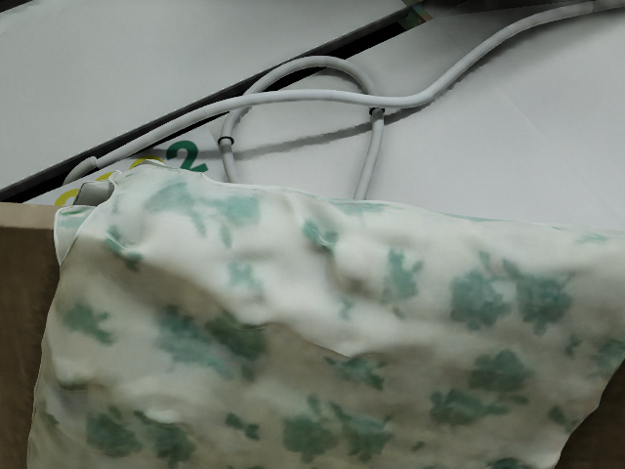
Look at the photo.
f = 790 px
How far into the scene is the white cable at pixel (260,86), counting from the camera? Answer in centimeters. Number only.
52.8

Work out how far the spot at (213,16) is from the camera's viewpoint. Answer in centimeters. Number only.
57.6

the spot at (515,80) or the spot at (342,260) nearer to camera
spot at (342,260)

Distance of the white cable at pixel (260,86) relative to the spot at (515,80)? Answer in centimeters. Number only.
17.8

Judging by depth only, is the spot at (536,24) nearer to the viewer than the spot at (463,266)? Yes or no?
No

Estimate depth: the spot at (534,34). Answer in centimeters. Number only.
58.0

